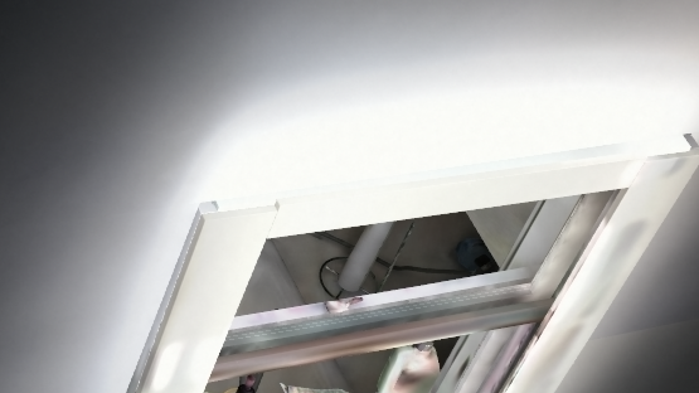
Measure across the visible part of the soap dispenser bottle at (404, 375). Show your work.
True span ≈ 8.9 cm
Endpoints: (385, 366), (430, 389)
Span in pixels = sqrt((430 - 385)^2 + (389 - 366)^2) = 51 px
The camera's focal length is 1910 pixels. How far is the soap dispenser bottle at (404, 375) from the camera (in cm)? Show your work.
Distance = focal length * true span / span in pixels = 1910 * 8.9 / 51 = 333.3 cm
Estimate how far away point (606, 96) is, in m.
2.561
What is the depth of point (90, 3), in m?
1.985
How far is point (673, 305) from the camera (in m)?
3.164
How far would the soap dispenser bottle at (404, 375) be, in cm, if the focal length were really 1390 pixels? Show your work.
Distance = focal length * true span / span in pixels = 1390 * 8.9 / 51 = 242.6 cm
